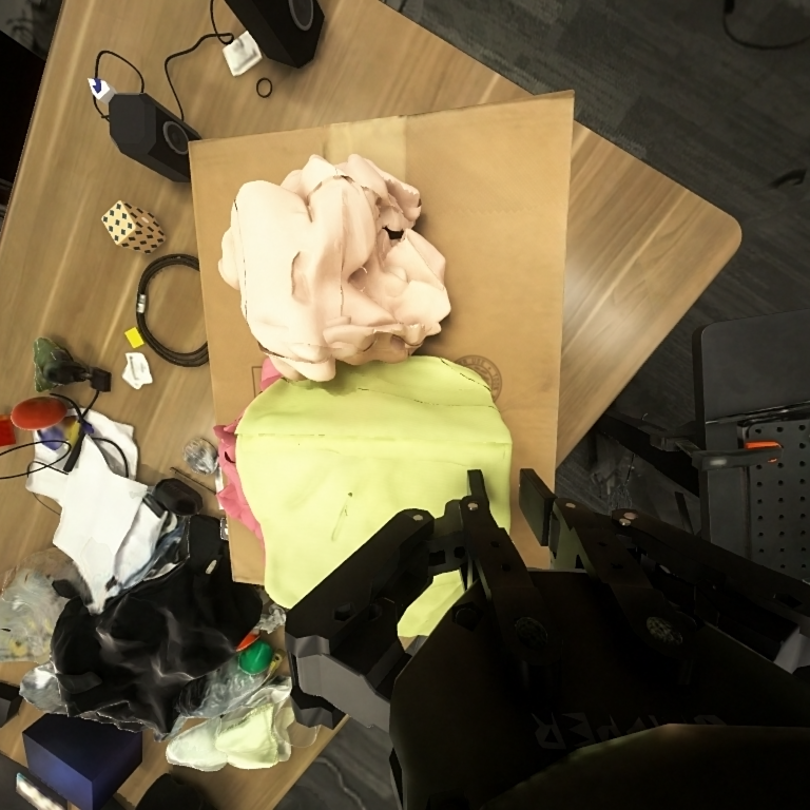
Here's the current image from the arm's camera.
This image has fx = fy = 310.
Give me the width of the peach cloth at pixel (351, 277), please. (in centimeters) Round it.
14 cm

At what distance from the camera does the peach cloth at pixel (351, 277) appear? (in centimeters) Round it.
24 cm

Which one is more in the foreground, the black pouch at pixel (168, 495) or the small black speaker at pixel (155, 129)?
the small black speaker

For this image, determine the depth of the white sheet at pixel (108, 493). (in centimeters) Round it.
67 cm

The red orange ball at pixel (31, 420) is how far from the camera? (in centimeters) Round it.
65 cm

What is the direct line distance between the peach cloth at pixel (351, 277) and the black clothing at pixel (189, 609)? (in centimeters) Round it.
76 cm

